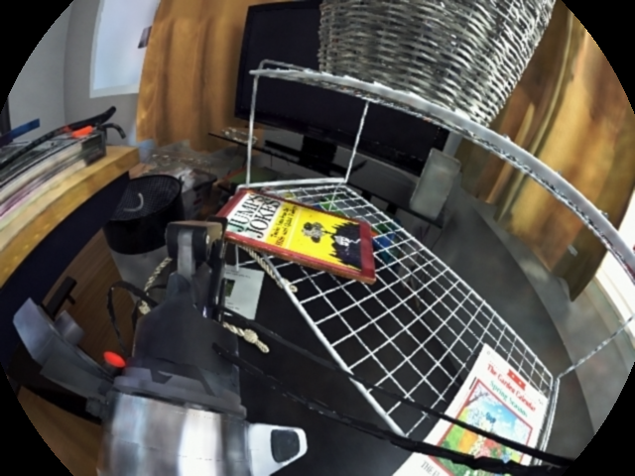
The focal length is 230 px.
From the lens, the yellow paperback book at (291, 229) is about 252 mm away.
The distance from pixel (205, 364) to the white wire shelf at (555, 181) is 177 mm.
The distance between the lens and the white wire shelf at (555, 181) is 54 mm.
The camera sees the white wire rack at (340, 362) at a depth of 186 mm.
